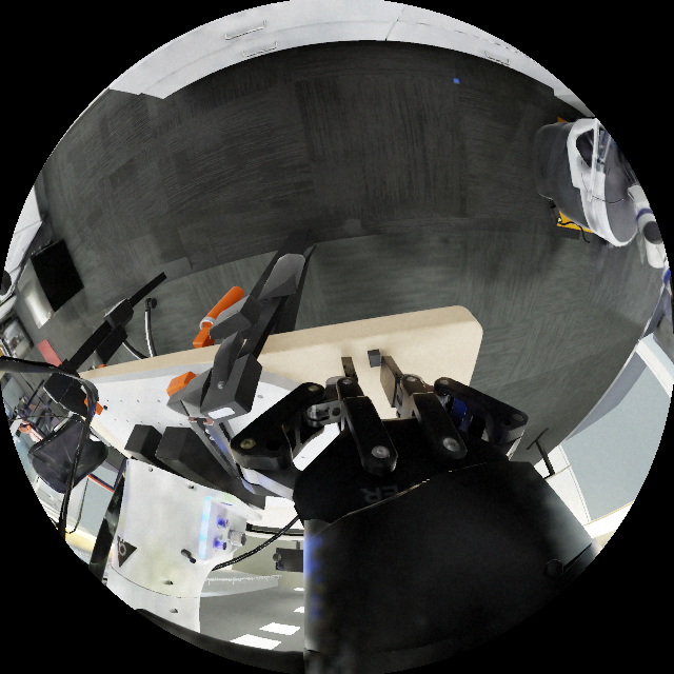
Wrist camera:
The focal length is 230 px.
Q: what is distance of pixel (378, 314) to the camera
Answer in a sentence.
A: From the lens, pixel (378, 314) is about 1058 mm away.
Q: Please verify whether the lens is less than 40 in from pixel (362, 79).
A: yes
